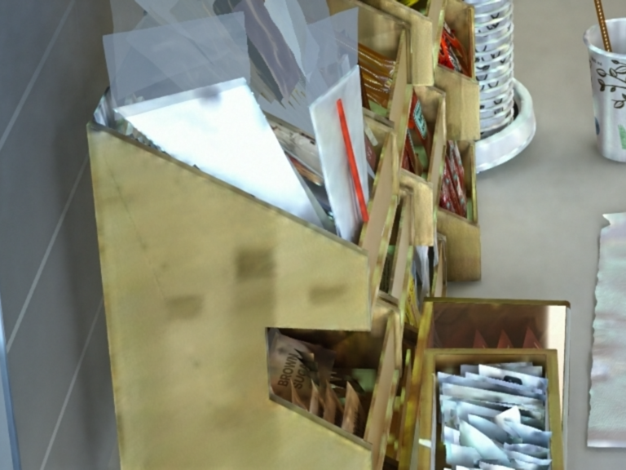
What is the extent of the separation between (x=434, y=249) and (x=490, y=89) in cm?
27.7

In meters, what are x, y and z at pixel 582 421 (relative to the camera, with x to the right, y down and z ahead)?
(0.202, 0.140, 1.609)

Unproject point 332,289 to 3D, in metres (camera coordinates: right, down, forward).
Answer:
(0.011, 0.031, 1.217)

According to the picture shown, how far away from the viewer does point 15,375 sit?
115.3cm

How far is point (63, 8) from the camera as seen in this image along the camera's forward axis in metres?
1.260

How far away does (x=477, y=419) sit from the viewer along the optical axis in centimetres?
131.7

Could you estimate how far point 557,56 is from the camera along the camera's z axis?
220.1cm

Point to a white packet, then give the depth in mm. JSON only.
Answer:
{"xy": [332, 144], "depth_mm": 1201}

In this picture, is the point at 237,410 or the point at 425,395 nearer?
the point at 237,410

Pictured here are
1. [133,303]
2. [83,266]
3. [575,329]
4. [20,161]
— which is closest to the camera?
[20,161]

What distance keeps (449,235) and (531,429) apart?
479 millimetres

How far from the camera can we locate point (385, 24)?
148.9cm

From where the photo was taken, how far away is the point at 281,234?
120.4cm

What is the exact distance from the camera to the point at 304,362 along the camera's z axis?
4.531 ft

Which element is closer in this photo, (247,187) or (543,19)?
(247,187)

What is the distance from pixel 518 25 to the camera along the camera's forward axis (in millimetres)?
2276

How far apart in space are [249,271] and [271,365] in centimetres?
16.2

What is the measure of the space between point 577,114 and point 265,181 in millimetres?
900
